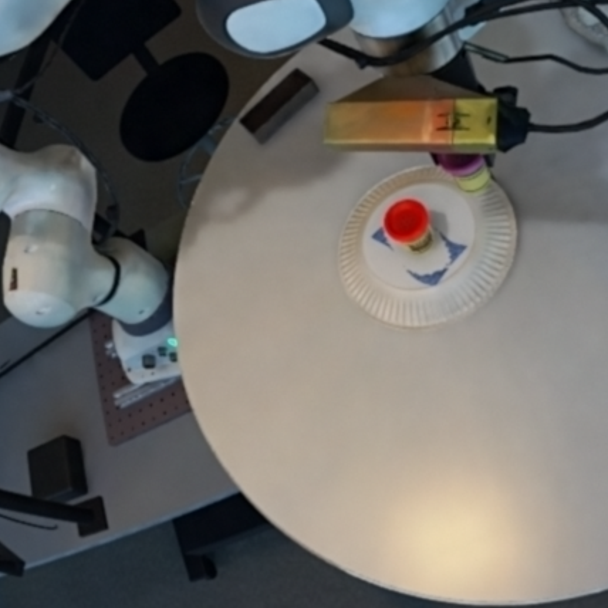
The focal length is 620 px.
depth of pixel [24, 412] around 1.231 metres
what is distance of the white paper plate near [377, 291] to the camera around 0.724 metres
Who's closer to the camera, the chair near [135, 12] or pixel [291, 266]? pixel [291, 266]
What's the camera depth reading for pixel [361, 472]? around 0.666 metres
The black rectangular block near [273, 111] — depth? around 0.890 metres
How far do you reckon pixel [333, 175] is from the black rectangular block near [273, 111]? around 0.152 metres
Which is the more faraway one, pixel [333, 175] or pixel [208, 2]? pixel [333, 175]
Camera-wise, pixel [456, 540] or pixel [230, 388], which is closer? pixel [456, 540]
